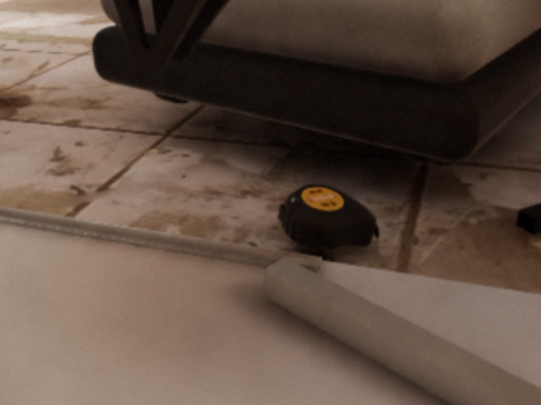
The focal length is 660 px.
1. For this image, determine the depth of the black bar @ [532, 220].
56.6 centimeters
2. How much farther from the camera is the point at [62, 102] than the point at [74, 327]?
55.2 centimeters
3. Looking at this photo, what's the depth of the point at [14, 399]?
30.0 centimeters
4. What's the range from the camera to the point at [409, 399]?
28.9 centimeters
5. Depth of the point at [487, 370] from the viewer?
27.7 centimeters
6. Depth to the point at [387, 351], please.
30.2 centimeters
